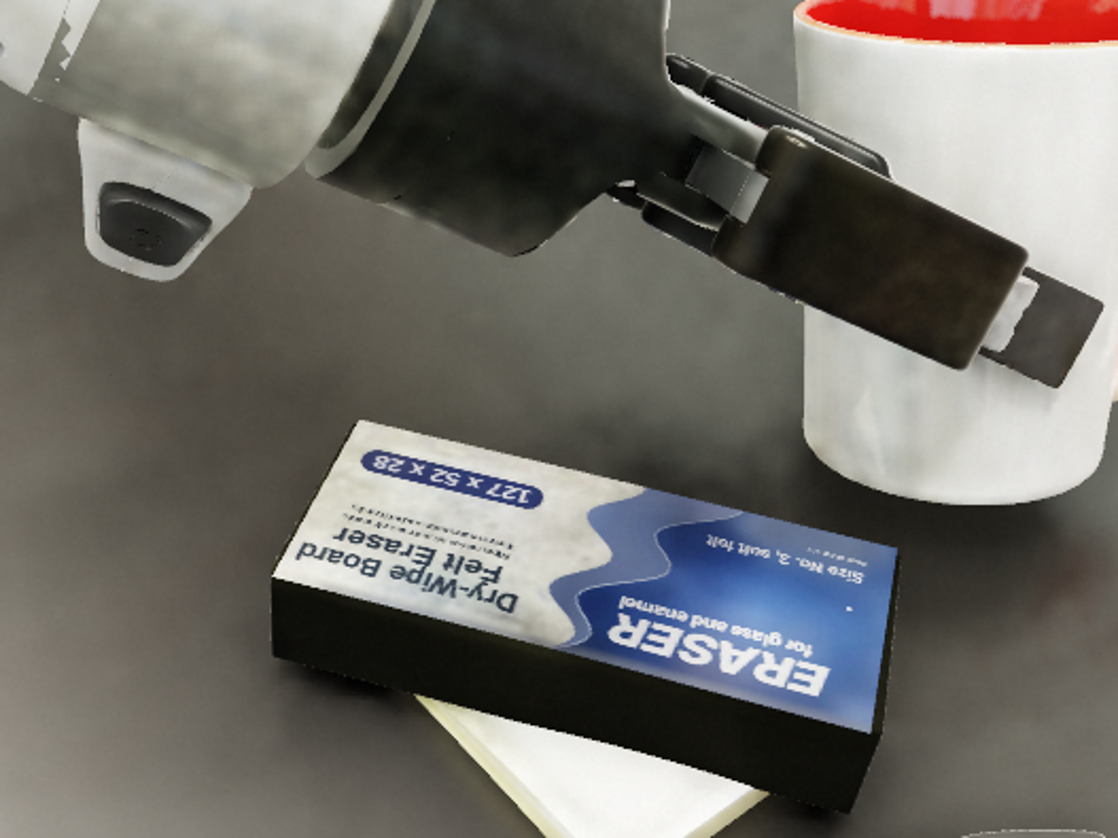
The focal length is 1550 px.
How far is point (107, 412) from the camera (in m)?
0.408
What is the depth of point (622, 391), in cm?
42.6
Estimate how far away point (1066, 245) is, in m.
0.336
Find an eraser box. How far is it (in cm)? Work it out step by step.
Position in the image: (777, 648)
Endpoints: (295, 524), (888, 685)
Apparent span = sqrt((888 - 295)^2 + (685 - 524)^2) = 614 px
Actual span: about 12.7 cm
Depth = focal length * actual span / apparent span = 1550 * 12.7 / 614 = 32.1 cm
